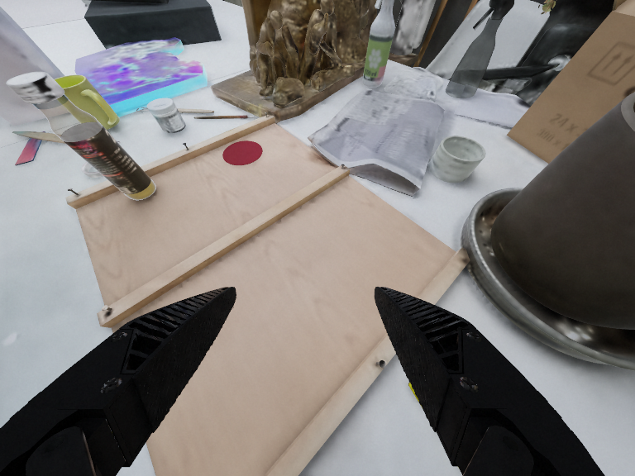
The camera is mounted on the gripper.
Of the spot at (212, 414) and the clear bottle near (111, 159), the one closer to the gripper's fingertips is the spot at (212, 414).
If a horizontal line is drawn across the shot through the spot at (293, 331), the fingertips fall above it.
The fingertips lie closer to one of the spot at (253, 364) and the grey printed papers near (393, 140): the spot at (253, 364).
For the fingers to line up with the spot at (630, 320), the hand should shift 339 millimeters right.
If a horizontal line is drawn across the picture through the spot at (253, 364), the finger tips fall above it.
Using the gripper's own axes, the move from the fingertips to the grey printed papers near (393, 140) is 180 millimeters right, 153 millimeters up and 354 millimeters forward.
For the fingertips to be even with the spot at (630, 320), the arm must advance 37 millimeters.
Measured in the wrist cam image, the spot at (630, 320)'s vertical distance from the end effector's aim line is 70 millimeters down.
